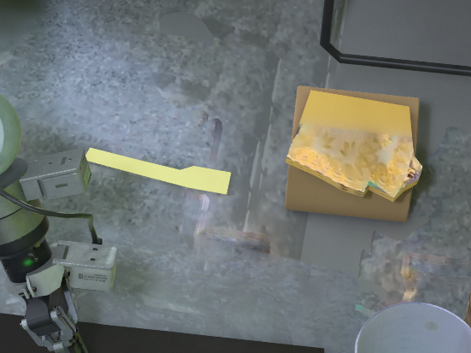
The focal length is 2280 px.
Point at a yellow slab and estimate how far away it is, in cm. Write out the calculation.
Pixel: (355, 144)
Endpoints: (295, 134), (414, 155)
Size in the image = √((414 - 295)² + (155 - 134)²) = 121 px
Real size ≈ 13.0 cm
Depth = focal length · real size / size in the image = 2280 · 13.0 / 121 = 245.0 cm
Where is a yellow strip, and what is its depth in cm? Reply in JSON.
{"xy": [219, 184], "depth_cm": 253.6}
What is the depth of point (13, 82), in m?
2.628
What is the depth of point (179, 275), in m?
2.464
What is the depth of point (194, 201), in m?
2.525
